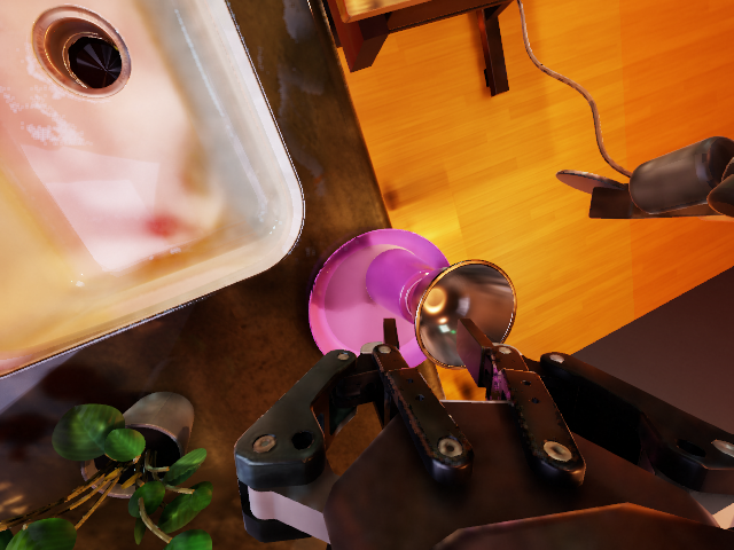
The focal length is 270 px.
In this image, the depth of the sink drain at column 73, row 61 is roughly 42.9 centimeters.
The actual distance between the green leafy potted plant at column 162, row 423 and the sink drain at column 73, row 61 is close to 56.9 centimeters.
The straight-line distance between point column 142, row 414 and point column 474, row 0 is 117.2 centimeters.
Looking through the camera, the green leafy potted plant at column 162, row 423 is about 26.0 centimeters away.
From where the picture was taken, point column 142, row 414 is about 26.3 centimeters away.
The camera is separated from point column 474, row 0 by 78.0 centimeters.
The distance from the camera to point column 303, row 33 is 27.2 centimeters.
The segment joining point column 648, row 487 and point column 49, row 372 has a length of 44.3 centimeters.
